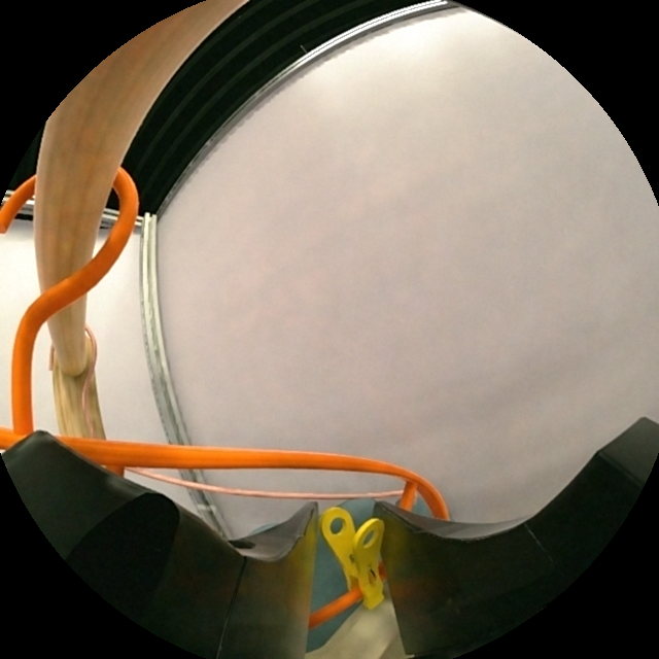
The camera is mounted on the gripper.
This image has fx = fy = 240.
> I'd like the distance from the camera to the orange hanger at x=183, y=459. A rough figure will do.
Depth: 5 cm.
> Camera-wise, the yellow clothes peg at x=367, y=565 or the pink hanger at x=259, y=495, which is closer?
That would be the yellow clothes peg.
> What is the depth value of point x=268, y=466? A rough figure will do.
I'd say 6 cm.
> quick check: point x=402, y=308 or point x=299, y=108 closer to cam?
Point x=402, y=308, by the look of it.
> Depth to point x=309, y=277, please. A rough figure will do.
Close to 22 cm.
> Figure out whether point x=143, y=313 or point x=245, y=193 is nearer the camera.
The nearer one is point x=245, y=193.
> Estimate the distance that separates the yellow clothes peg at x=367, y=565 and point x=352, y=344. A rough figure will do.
Somewhere around 16 cm.
